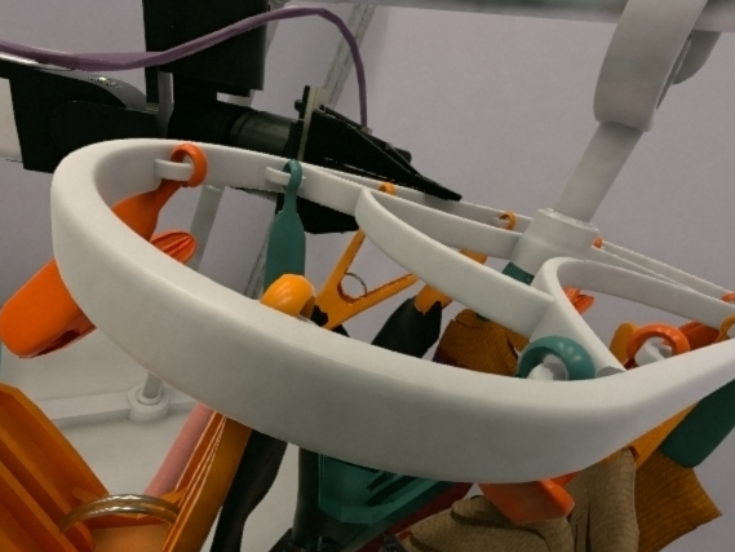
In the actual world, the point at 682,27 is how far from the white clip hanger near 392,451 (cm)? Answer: 12.7
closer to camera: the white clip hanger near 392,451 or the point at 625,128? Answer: white clip hanger near 392,451
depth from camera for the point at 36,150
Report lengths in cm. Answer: 20.4
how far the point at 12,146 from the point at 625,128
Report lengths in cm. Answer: 30.6
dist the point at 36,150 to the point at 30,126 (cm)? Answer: 1.4
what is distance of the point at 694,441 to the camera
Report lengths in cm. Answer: 16.0
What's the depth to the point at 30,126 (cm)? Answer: 19.8
